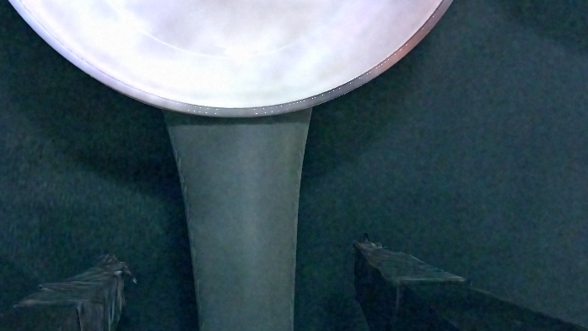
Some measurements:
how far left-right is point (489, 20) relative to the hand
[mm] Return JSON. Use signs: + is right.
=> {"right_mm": 69}
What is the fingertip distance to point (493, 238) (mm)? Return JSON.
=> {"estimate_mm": 70}
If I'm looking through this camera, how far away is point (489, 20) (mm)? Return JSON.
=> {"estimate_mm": 178}
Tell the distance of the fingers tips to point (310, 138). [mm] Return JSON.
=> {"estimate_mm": 41}
